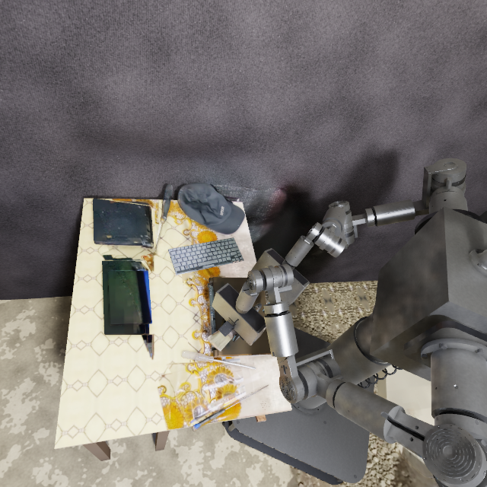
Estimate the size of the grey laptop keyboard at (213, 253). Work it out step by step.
True size: about 25.4 cm
Opposite edges: (171, 261), (238, 249)
Apparent size = sqrt((238 - 171)^2 + (261 - 249)^2) = 68 px
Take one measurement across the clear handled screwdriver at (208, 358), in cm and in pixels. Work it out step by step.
True size: about 22.5 cm
Opposite edges: (181, 353), (255, 368)
Apparent size = sqrt((255 - 181)^2 + (368 - 353)^2) = 76 px
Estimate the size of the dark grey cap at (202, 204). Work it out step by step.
True size: about 29.2 cm
Opposite edges: (179, 188), (237, 228)
Apparent size = sqrt((237 - 179)^2 + (228 - 188)^2) = 70 px
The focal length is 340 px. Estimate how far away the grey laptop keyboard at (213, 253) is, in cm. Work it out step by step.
Depth = focal length * true size / apparent size = 340 * 25.4 / 68 = 127.0 cm
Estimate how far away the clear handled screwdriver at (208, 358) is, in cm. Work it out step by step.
Depth = focal length * true size / apparent size = 340 * 22.5 / 76 = 100.7 cm
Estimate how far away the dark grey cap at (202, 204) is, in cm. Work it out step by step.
Depth = focal length * true size / apparent size = 340 * 29.2 / 70 = 141.8 cm
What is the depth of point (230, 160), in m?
1.384
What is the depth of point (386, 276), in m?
0.951
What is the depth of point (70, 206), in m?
1.363
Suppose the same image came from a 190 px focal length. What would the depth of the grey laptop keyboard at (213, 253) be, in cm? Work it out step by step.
Depth = focal length * true size / apparent size = 190 * 25.4 / 68 = 71.0 cm
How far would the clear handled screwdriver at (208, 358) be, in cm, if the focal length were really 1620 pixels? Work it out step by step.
Depth = focal length * true size / apparent size = 1620 * 22.5 / 76 = 479.6 cm
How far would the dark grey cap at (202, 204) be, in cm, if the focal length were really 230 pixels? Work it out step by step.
Depth = focal length * true size / apparent size = 230 * 29.2 / 70 = 95.9 cm
